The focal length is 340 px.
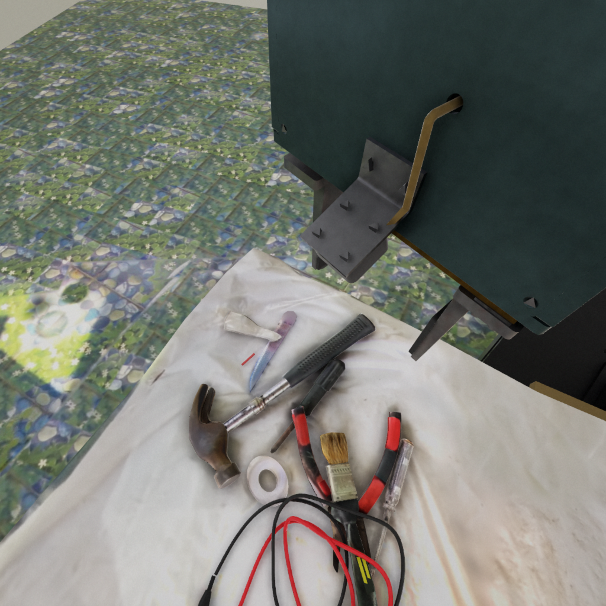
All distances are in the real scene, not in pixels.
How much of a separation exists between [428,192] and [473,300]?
4.7 centimetres

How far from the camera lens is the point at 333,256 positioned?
132 mm

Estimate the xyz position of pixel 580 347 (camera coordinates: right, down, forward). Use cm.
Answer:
(63.3, 10.2, 76.6)

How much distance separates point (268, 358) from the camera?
428 millimetres

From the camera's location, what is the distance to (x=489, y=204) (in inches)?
4.12

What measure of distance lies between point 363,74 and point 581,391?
87.2 cm

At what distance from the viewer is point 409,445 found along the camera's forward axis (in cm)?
36.6

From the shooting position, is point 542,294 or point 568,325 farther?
point 568,325

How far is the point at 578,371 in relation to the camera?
73.8 centimetres

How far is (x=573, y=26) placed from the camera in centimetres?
7.0

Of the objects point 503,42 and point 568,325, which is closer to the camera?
point 503,42

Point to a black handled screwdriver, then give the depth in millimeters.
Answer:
(309, 406), 384 millimeters

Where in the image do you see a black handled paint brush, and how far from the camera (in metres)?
(335, 453), 0.354 metres

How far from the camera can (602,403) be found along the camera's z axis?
0.663 metres

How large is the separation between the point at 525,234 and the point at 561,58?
1.72 inches

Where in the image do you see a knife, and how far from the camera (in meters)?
(271, 346), 0.437 meters

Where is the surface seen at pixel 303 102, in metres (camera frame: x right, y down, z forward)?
(0.000, -0.085, 0.143)

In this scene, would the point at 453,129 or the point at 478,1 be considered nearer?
the point at 478,1

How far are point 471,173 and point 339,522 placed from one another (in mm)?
348

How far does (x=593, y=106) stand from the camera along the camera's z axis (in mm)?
74
